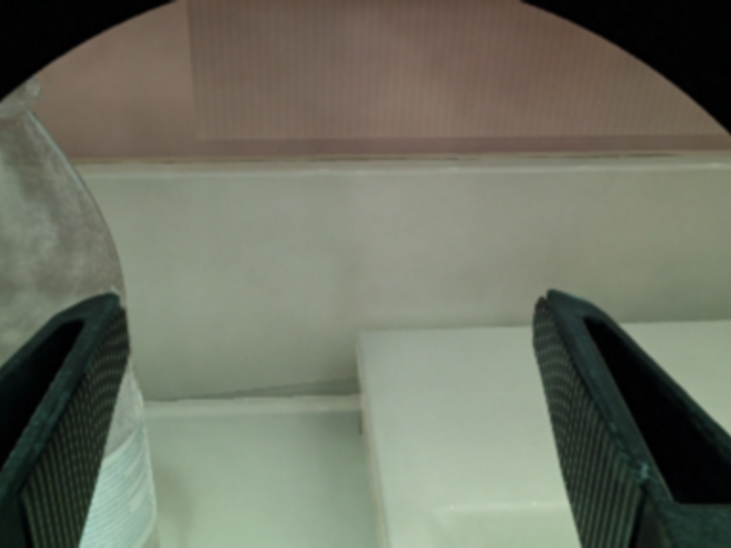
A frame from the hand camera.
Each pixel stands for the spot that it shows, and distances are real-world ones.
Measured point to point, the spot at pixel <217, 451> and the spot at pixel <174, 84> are seven inches apart.
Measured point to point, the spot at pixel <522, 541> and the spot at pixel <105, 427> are nine inches apart.
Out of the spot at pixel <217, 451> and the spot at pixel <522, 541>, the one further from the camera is the spot at pixel <217, 451>.
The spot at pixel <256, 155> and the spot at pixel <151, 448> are six inches apart.
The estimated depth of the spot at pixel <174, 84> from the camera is fourteen inches.
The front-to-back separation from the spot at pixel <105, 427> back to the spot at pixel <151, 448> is twelve inches.
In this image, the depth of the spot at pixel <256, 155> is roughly fifteen inches.
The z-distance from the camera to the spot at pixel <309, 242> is sixteen inches.
